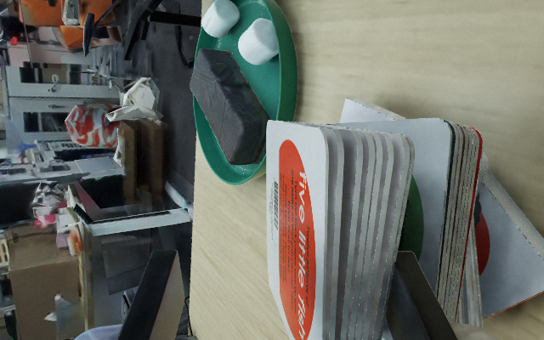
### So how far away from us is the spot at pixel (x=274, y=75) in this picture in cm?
34.1

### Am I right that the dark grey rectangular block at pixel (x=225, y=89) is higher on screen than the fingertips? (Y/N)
Y

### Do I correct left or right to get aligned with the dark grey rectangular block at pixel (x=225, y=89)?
left

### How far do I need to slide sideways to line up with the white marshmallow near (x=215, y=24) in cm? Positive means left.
5.7

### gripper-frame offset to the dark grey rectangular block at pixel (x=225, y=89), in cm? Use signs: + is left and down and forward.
[4.5, 1.7, 25.2]

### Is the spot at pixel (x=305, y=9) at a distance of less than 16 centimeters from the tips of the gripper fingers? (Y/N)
N

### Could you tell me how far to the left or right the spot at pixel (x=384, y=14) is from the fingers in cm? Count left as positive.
-6.5

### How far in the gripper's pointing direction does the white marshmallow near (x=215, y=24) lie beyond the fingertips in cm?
30.0

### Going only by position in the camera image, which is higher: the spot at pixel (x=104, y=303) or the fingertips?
the fingertips

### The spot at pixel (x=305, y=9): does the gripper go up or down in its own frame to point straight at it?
up

